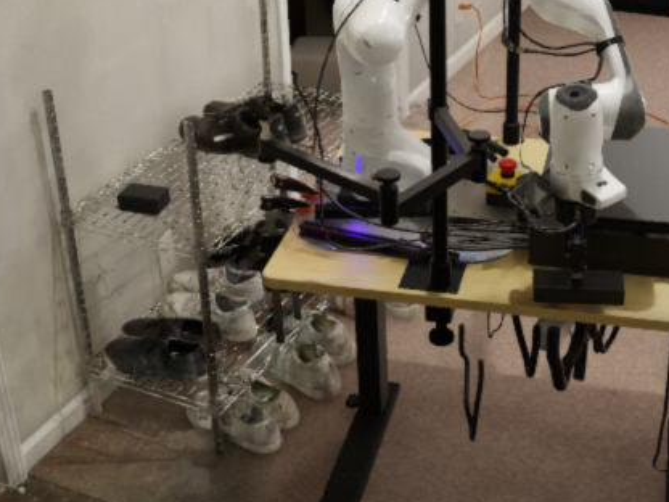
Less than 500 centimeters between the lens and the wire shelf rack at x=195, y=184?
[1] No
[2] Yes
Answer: [2]
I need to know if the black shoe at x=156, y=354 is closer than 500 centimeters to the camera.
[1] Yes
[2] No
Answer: [1]
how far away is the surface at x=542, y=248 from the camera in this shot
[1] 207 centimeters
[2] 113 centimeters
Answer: [1]
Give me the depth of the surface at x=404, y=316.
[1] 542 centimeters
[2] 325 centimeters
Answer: [2]
